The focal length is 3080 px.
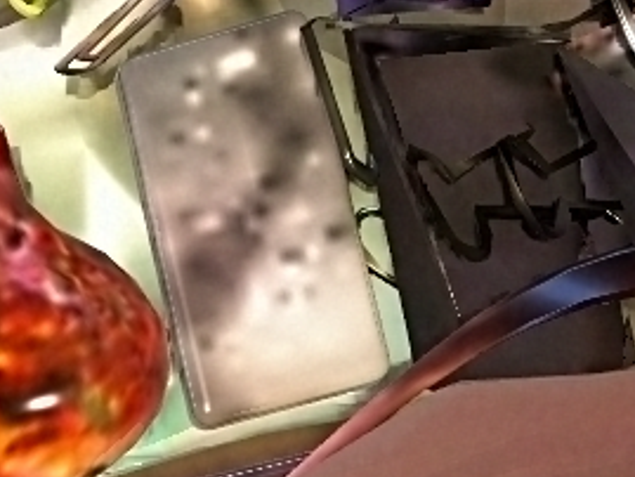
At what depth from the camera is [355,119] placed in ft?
1.225

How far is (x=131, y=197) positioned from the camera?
1.214ft

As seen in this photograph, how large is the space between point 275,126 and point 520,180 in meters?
0.030

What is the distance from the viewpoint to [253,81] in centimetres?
36.3

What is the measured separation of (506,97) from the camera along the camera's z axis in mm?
370

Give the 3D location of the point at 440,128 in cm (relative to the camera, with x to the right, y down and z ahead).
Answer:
(1.4, -1.3, 36.5)

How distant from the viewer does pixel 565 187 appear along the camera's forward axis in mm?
369

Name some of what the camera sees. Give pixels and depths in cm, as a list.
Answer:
- speckled eraser (241, 149): 36.2 cm

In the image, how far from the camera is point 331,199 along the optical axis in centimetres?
36.3

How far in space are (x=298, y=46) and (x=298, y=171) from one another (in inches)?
0.59

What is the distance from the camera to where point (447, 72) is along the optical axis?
368mm

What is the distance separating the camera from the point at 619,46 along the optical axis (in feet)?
1.207

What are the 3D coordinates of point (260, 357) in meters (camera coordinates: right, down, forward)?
(-0.007, 0.014, 0.359)
